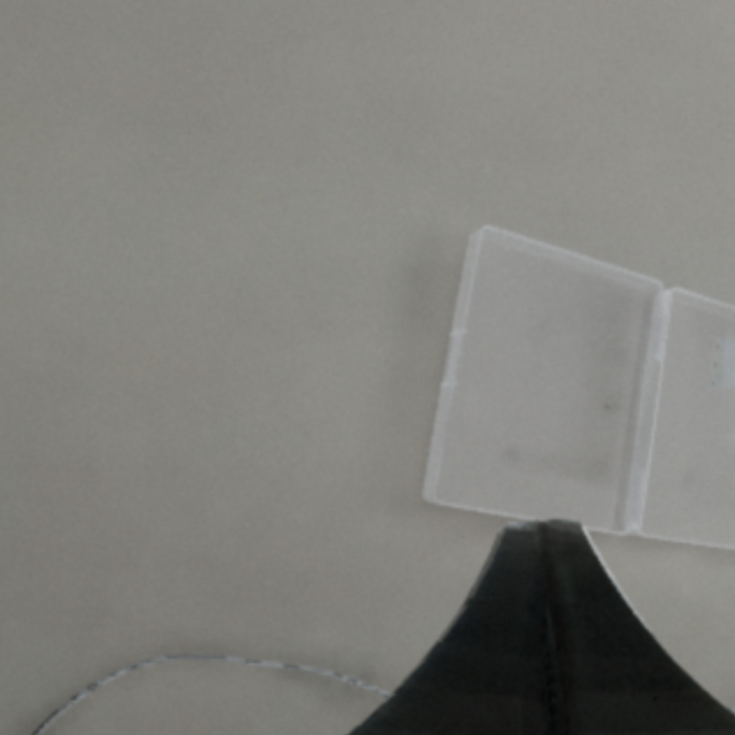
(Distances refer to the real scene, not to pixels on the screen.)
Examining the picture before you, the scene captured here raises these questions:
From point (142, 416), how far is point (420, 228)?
128mm

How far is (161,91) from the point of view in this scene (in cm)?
32.1

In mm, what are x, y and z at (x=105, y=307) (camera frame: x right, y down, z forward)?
(-93, -20, 310)

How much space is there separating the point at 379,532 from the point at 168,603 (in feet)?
0.270

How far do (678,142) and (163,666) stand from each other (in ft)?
1.028

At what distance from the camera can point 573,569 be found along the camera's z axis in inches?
3.82

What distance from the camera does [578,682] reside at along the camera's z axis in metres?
0.075

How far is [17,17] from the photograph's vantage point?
0.307 meters

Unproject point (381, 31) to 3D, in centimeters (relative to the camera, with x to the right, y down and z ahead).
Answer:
(0.2, -13.7, 34.9)

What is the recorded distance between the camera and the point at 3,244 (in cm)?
30.1

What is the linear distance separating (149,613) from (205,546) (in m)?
0.032

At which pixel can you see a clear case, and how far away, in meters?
[731, 393], 0.381 meters

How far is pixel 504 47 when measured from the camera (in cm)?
36.5

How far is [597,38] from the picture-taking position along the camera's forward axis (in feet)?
1.246

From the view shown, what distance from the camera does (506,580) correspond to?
0.096 metres
